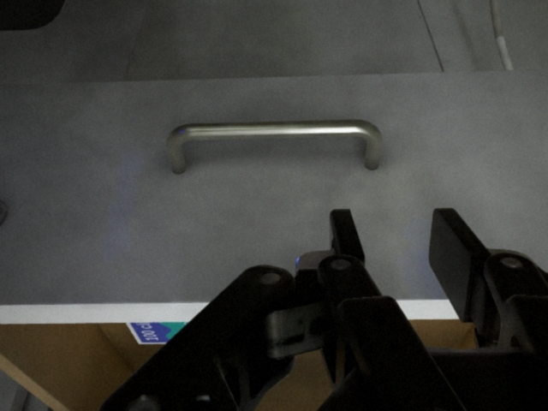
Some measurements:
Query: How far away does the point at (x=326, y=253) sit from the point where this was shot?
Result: 14.1 centimeters
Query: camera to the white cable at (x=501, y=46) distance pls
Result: 58.3 centimeters
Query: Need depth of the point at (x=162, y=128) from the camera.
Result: 27.7 centimeters
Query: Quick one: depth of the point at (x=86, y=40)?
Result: 74.8 centimeters
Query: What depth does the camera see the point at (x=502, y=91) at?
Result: 28.6 centimeters
